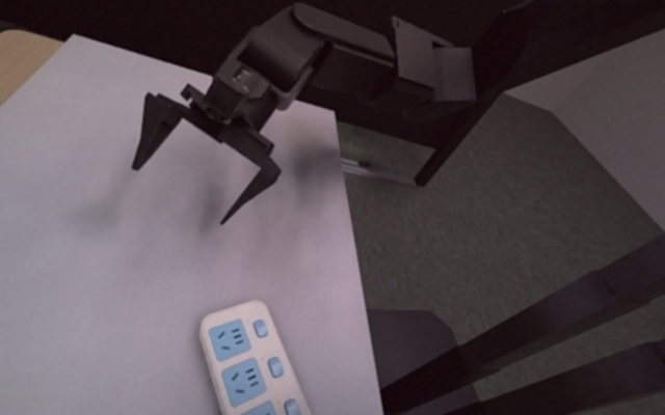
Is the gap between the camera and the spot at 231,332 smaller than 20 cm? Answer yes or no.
No
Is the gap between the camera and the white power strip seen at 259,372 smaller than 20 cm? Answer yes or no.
No
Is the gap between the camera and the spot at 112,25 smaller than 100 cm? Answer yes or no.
No
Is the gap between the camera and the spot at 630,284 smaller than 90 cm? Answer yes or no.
Yes
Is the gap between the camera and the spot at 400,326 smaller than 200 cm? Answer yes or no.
Yes
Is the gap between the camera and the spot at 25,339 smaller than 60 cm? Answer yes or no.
Yes
